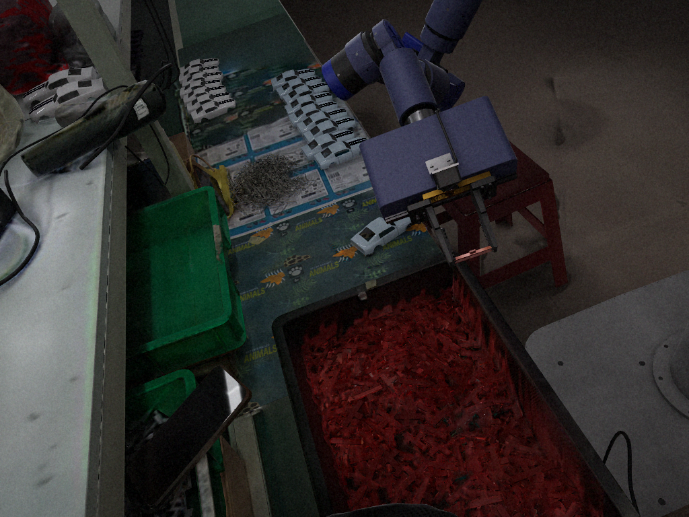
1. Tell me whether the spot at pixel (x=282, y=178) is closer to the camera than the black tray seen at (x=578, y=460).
No
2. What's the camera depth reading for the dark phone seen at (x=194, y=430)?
62 centimetres
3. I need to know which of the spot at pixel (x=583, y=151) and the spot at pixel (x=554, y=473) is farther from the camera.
The spot at pixel (x=583, y=151)
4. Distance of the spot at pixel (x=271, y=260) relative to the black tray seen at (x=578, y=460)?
66 centimetres
